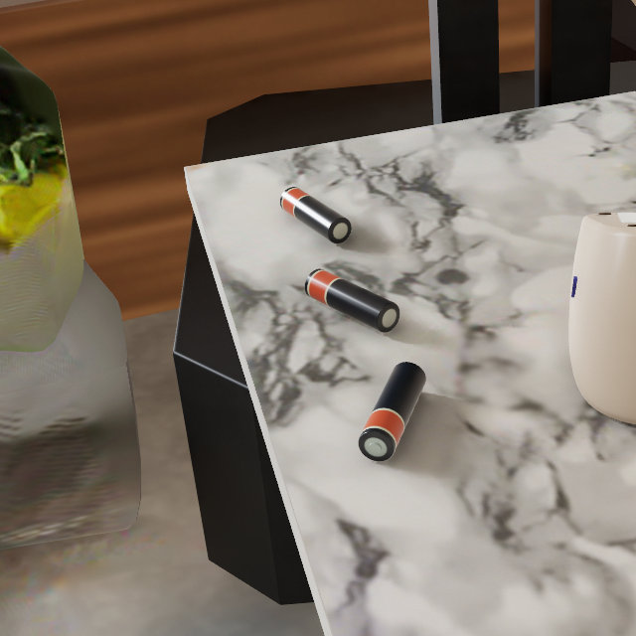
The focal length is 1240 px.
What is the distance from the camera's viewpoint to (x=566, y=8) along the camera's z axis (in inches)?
40.36

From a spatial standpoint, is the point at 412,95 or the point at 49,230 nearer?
the point at 49,230

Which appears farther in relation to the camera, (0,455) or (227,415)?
(0,455)

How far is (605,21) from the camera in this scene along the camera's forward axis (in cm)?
103.1

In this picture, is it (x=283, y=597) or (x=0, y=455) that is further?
(x=0, y=455)

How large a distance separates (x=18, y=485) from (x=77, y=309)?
0.172 m

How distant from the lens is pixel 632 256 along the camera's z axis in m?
0.459

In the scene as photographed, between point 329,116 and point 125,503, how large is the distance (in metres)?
0.471

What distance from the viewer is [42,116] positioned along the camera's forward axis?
1105 millimetres

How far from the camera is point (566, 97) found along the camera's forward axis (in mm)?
1064

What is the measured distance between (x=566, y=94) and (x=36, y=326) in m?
0.494

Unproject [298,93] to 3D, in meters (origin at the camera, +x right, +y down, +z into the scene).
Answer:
(-0.022, -0.253, 1.405)

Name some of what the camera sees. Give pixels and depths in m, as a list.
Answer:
- battery (408, 376): 0.487 m

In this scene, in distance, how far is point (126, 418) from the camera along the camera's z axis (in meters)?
1.097

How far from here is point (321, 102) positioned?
1.375 metres

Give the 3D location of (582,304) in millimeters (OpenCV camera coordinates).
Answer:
(104, -5, 490)

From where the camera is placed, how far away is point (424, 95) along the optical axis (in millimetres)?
1365

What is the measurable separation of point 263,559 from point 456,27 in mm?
463
